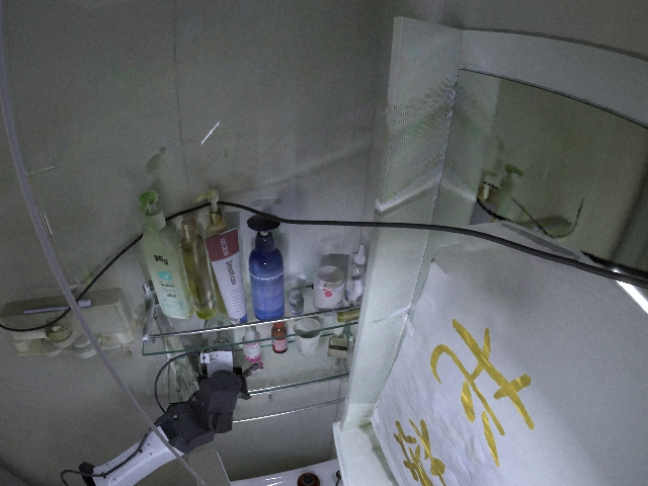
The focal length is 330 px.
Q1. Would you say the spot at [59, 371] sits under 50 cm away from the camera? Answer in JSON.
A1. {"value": false}

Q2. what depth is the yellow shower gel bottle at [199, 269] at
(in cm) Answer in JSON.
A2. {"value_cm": 55.4}

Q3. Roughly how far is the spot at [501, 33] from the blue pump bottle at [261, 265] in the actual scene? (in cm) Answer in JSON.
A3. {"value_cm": 48.5}

